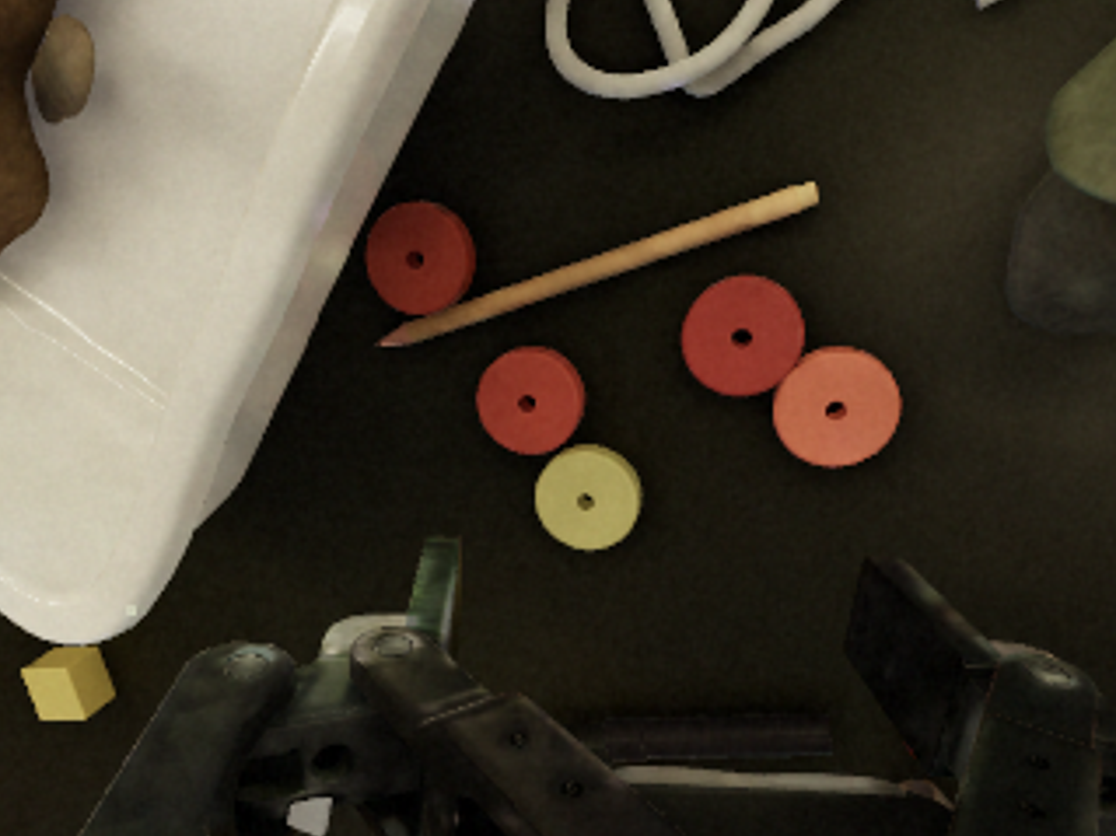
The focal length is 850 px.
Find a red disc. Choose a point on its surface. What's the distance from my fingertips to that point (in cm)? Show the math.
Where the fingertips would meet: pixel (652, 573), depth ≈ 17.1 cm
Red disc: pixel (757, 358), depth ≈ 26.5 cm
Forward = object depth − fingertip depth = 26.5 − 17.1 = 9.4 cm
Right of the fingertips ≈ 5.1 cm
Down from the fingertips ≈ -6.0 cm
Straight-line distance = √(forward² + right² + down²) = √(9.4² + 5.1² + (-6.0)²) = 12.3 cm
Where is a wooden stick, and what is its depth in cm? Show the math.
Position in the image: (568, 278)
Opposite edges: (379, 346), (814, 192)
Size in pixels = √((814 − 379)² + (346 − 192)²) = 461 px
Real size ≈ 15.0 cm
Depth = focal length × real size ÷ size in pixels = 850 × 15.0 ÷ 461 = 27.7 cm
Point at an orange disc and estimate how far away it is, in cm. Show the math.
Position in the image: (799, 424)
Opposite edges: (836, 347), (836, 465)
Size in pixels = 465 − 347 = 118 px
Real size ≈ 3.7 cm
Depth = focal length × real size ÷ size in pixels = 850 × 3.7 ÷ 118 = 26.7 cm
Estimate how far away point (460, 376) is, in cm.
30.7
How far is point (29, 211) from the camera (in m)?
0.303
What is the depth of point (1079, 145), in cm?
18.6
